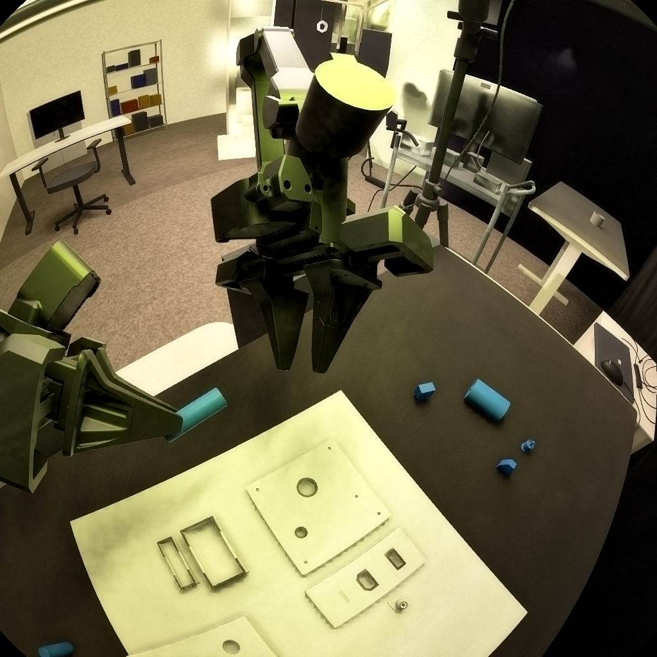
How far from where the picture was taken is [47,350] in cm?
8.0

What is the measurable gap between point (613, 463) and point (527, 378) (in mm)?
235

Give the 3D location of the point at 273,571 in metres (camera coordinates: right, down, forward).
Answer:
(-0.054, 0.238, 0.233)

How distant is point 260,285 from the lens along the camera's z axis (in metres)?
0.232

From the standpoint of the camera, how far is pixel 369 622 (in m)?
0.203

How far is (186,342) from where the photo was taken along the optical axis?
106.3cm

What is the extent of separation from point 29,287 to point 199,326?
1465 mm

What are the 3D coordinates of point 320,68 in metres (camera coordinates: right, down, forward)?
(-0.005, -0.170, 0.151)

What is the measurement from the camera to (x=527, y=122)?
35.17 inches

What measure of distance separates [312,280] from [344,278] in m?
0.023

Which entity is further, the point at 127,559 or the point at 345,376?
the point at 345,376

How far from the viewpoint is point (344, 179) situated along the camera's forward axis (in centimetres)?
23.5

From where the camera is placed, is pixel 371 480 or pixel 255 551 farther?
pixel 371 480

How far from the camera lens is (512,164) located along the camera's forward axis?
1.111m

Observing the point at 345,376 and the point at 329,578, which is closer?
the point at 329,578

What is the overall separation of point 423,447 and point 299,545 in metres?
0.185

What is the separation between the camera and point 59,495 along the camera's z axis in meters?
0.233
